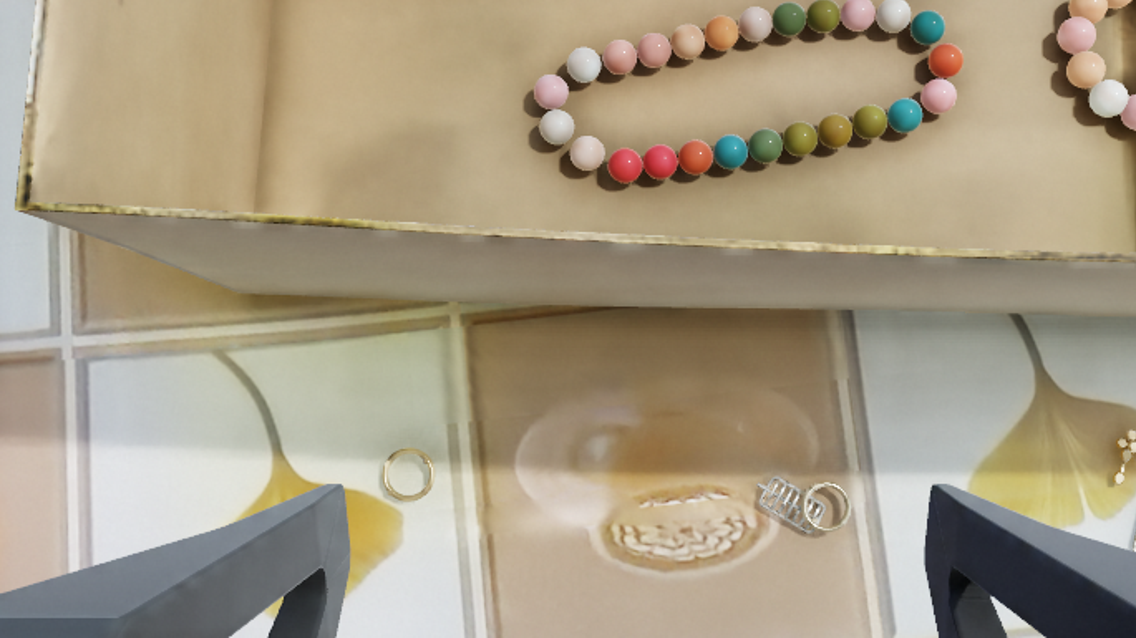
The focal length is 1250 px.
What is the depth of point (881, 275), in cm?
25.2
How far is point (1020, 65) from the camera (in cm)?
34.3
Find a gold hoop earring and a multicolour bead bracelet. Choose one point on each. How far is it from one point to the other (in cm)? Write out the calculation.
Gold hoop earring: at (432, 471), depth ≈ 32.7 cm
Multicolour bead bracelet: at (660, 52), depth ≈ 33.6 cm
Difference across the image ≈ 12.7 cm
Depth difference = 33.6 - 32.7 = 0.9 cm
Total distance = √(difference across the image² + depth difference²) = √(12.7² + 0.9²) = 12.7 cm
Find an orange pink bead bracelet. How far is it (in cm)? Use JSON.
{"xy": [1095, 4], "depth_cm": 33.6}
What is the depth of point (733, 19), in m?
0.347
